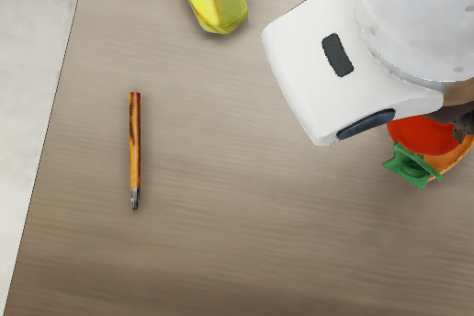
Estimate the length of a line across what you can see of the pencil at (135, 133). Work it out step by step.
Actual size ≈ 7.3 cm
Opposite edges: (135, 91), (135, 210)
Size in the image = 210 − 91 = 119 px
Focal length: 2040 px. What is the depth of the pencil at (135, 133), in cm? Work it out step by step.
Depth = focal length × actual size / size in the image = 2040 × 7.3 / 119 = 125.1 cm
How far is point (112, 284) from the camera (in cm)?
121.8
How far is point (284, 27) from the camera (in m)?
0.996
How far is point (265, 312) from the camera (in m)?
1.213
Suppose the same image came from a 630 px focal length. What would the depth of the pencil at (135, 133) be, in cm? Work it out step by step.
Depth = focal length × actual size / size in the image = 630 × 7.3 / 119 = 38.6 cm
